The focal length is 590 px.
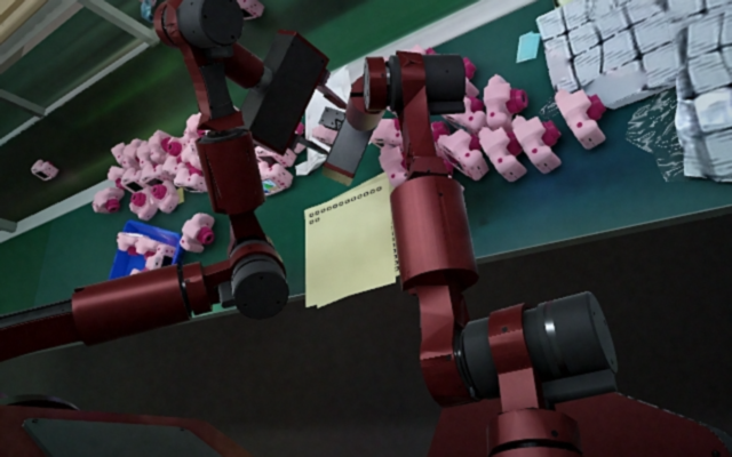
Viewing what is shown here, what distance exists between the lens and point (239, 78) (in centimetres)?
78.7

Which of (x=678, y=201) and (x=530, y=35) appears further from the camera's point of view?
(x=530, y=35)

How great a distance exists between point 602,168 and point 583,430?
22.03 inches

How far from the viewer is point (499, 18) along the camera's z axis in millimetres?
974

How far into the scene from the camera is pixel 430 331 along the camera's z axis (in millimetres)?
508

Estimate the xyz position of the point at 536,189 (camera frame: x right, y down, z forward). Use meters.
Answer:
(0.242, -0.056, 0.839)

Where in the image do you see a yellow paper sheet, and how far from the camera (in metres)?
(347, 231), 1.035 metres

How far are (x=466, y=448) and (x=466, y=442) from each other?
0.011m

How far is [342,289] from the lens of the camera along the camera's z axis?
100.2 centimetres

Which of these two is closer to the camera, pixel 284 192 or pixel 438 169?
pixel 438 169

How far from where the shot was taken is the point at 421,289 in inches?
20.82

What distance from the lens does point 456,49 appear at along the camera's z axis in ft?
3.317

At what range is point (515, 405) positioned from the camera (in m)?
0.436

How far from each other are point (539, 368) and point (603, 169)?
427mm

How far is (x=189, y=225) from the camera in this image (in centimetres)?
123.9

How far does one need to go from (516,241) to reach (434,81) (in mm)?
310

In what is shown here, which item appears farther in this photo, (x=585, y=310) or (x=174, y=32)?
(x=174, y=32)

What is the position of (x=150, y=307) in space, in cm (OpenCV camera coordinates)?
(-25.5, 9.4, 70.2)
